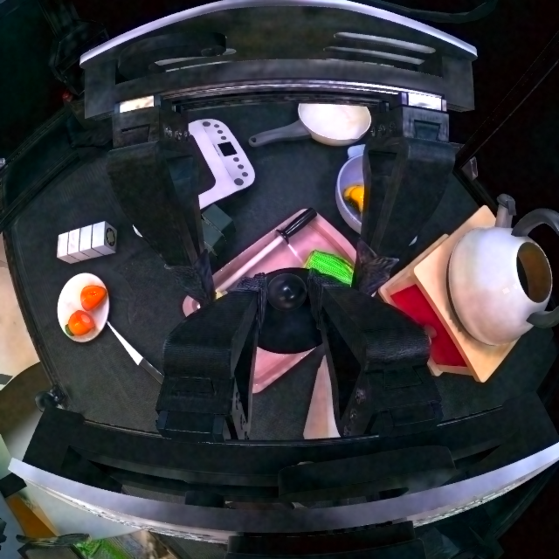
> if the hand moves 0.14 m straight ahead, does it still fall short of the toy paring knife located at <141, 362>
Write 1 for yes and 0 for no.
0
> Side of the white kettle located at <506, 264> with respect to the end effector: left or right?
right
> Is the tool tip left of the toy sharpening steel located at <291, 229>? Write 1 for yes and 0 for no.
1
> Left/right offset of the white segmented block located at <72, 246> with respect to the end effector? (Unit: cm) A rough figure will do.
29 to the left
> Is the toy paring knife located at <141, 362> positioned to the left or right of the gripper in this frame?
left
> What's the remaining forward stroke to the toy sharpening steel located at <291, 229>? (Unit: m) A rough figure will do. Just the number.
0.20
